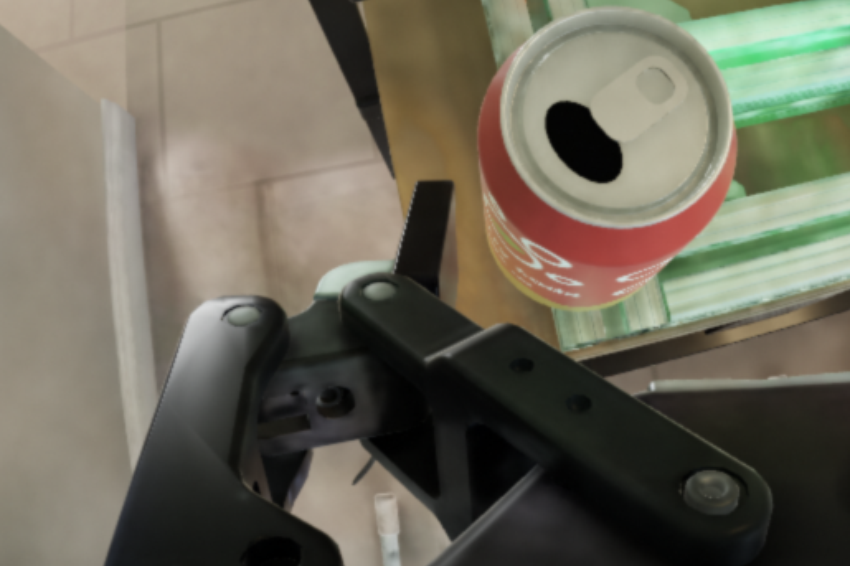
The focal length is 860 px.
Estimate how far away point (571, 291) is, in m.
0.244
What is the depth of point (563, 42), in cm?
20.1
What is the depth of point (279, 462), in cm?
11.6
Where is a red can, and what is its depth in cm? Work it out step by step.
Position in the image: (609, 157)
Edge pixels: (508, 59), (684, 247)
Size in pixels = √((684 − 508)² + (247 − 59)²) = 258 px
True size ≈ 6.0 cm
Distance = focal length × true size / size in pixels = 860 × 6.0 / 258 = 20.0 cm
